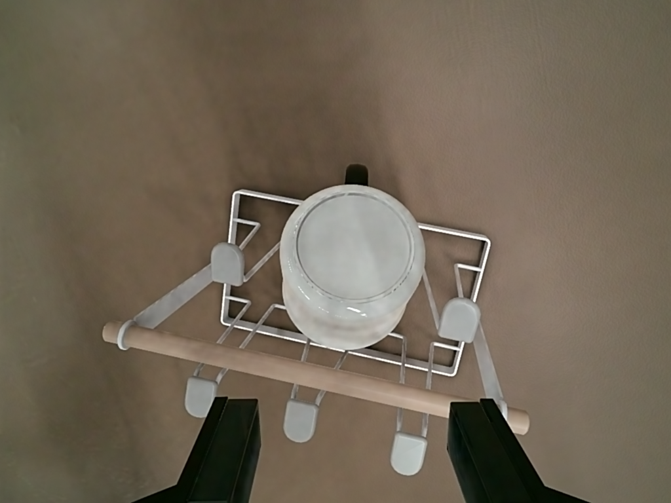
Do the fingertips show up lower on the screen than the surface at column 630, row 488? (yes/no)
No.
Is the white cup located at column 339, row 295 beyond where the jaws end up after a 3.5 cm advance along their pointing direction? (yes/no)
Yes.
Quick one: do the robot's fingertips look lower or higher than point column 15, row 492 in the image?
Higher.
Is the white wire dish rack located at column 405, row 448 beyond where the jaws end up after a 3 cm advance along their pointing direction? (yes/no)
Yes.
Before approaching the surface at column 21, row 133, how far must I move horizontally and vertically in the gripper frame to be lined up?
30.9 cm to the left; 9.7 cm up.
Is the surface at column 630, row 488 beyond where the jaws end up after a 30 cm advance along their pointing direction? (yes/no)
No.
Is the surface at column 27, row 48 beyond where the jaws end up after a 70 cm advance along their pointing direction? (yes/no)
No.
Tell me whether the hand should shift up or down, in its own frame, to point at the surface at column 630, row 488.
Down.
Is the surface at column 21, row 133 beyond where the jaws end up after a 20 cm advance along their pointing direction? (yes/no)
Yes.
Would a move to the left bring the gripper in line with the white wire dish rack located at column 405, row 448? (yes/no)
No.
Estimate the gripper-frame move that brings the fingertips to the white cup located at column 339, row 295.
0.5 cm to the left; 1.4 cm up; 8.2 cm forward.
